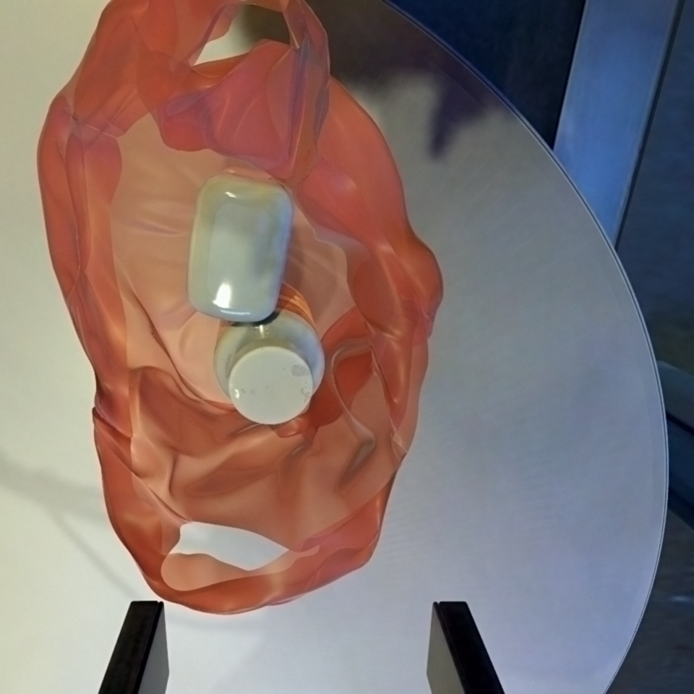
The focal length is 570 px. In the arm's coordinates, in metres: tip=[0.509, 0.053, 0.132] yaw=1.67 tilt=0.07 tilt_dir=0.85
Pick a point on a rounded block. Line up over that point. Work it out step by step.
Rounded block: pixel (233, 253)
Spot straight below the gripper: (274, 381)
Offset right in the picture ~ -0.016 m
Offset up in the picture ~ 0.059 m
Picture right, in the arm's axes = (cos(yaw), sin(yaw)) = (cos(1.67), sin(1.67)) = (-0.099, 0.995)
Picture up, in the arm's axes = (-sin(yaw), cos(yaw)) = (-0.995, -0.099)
Move = offset right * picture right + offset up * picture up = -0.016 * (-0.099, 0.995) + 0.059 * (-0.995, -0.099) = (-0.057, -0.022) m
New position = tip + move = (0.509, 0.053) + (-0.057, -0.022) = (0.452, 0.031) m
Distance to move = sqrt((-0.057)**2 + (-0.022)**2) = 0.061 m
Lined up before moving (within 0.02 m)? 0.061 >= 0.02, so no
